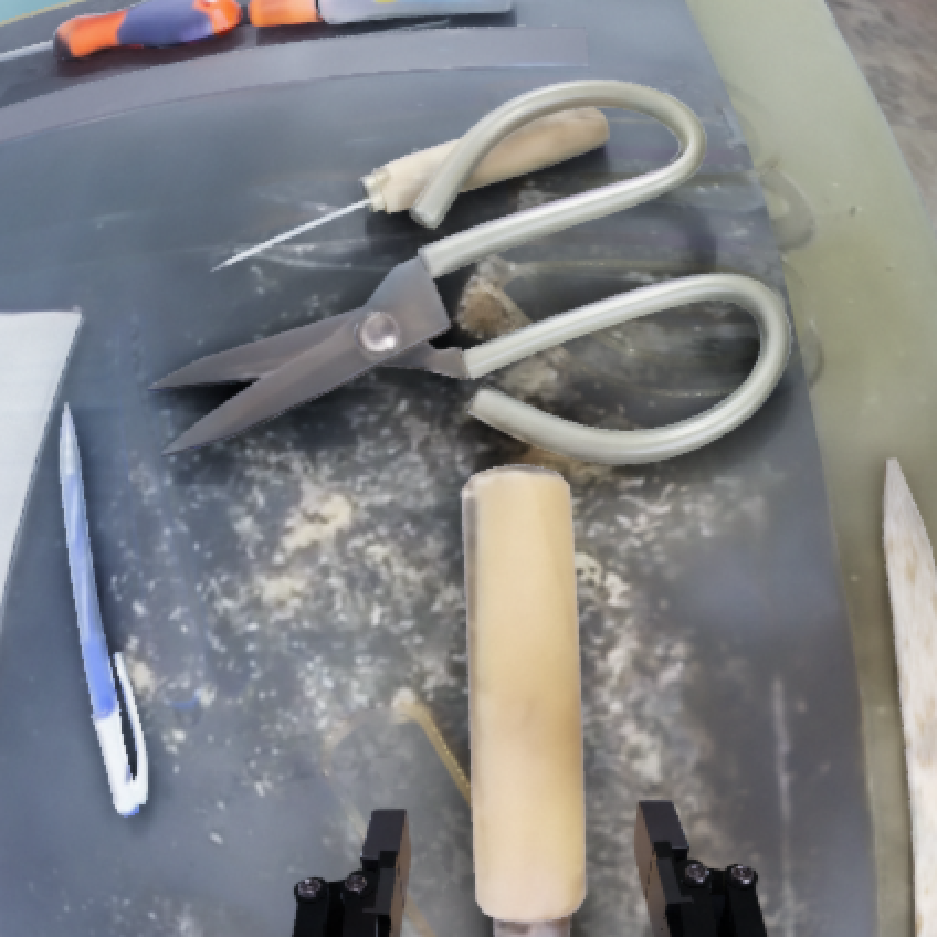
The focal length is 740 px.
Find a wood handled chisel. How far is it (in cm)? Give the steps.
Pixel: (529, 695)
Endpoints: (468, 718), (580, 715)
Apparent span = √((580 − 468)² + (718 − 715)²) = 112 px
True span ≈ 3.0 cm
Depth = focal length × true span / apparent span = 740 × 3.0 / 112 = 19.8 cm
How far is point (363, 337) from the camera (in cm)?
21.8
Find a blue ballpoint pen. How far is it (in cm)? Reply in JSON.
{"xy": [96, 635], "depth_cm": 20.9}
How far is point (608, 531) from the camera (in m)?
0.229
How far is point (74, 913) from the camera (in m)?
0.191
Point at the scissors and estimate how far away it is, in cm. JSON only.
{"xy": [376, 341], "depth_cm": 21.9}
